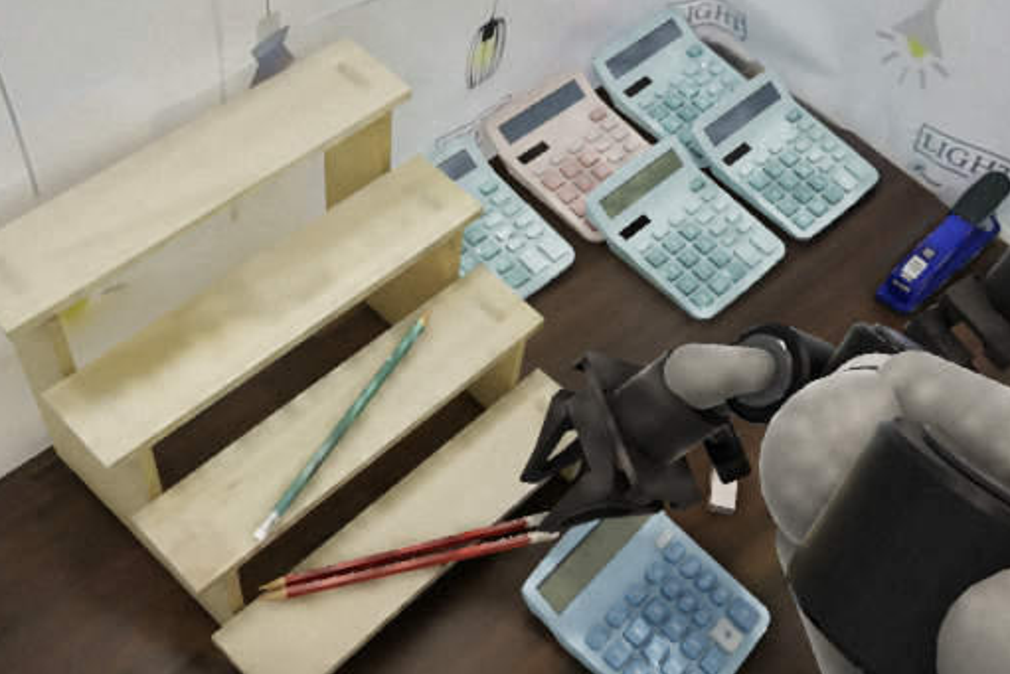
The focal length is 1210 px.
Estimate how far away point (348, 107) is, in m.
0.810
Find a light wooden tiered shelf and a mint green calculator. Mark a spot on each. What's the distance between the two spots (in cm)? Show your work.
Light wooden tiered shelf: pixel (107, 421), depth ≈ 72.4 cm
Mint green calculator: pixel (744, 157), depth ≈ 113.0 cm
Difference across the image ≈ 49.9 cm
Depth difference = 113.0 − 72.4 = 40.6 cm
Distance = √(difference across the image² + depth difference²) = √(49.9² + 40.6²) = 64.3 cm
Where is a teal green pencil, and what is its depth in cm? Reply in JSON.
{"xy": [327, 451], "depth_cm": 79.0}
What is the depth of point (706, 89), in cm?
117.9
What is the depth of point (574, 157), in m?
1.110
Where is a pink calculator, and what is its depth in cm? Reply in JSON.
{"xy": [544, 143], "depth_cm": 111.2}
